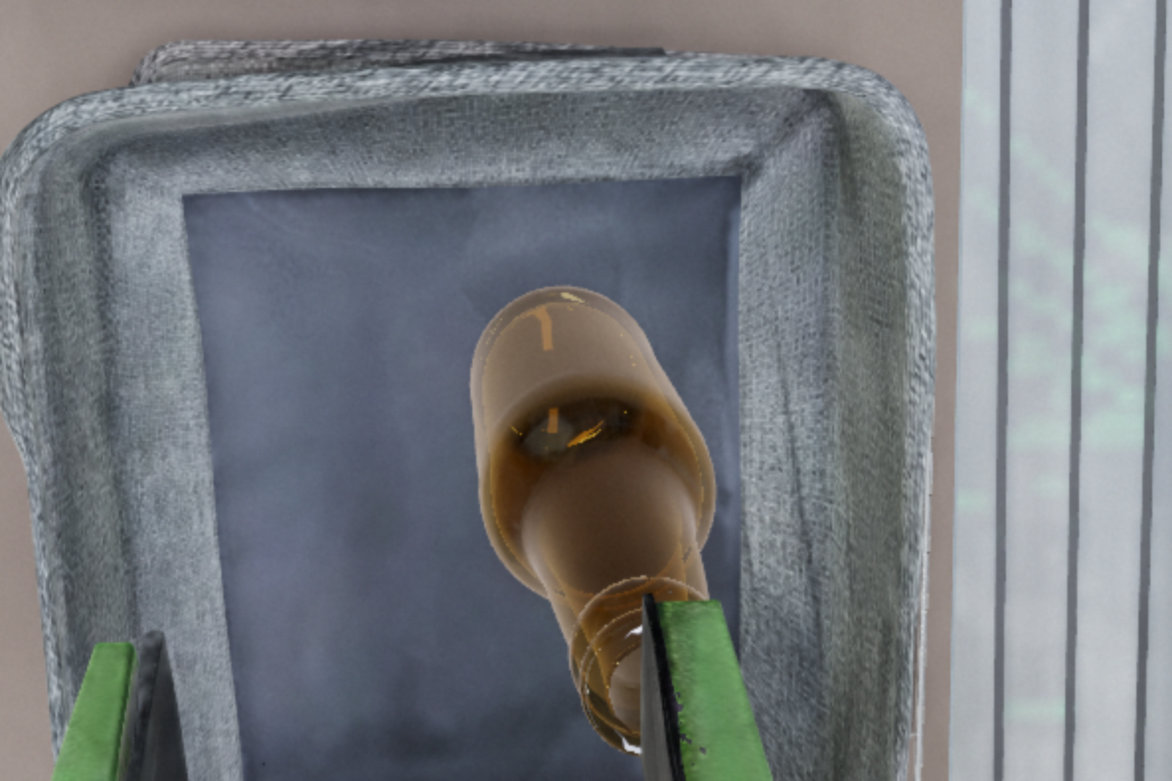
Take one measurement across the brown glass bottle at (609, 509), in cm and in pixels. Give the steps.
Actual span ≈ 5.1 cm
Endpoints: (506, 567), (709, 454)
Span in pixels = √((709 - 506)² + (567 - 454)²) = 232 px
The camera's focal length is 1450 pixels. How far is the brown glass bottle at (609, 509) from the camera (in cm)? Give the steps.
Depth = focal length × actual span / span in pixels = 1450 × 5.1 / 232 = 31.9 cm
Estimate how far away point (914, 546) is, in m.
0.36
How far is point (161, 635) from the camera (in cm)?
14.9
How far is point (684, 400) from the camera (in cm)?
43.2
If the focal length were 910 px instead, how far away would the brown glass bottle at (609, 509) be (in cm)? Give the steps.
Depth = focal length × actual span / span in pixels = 910 × 5.1 / 232 = 20.0 cm
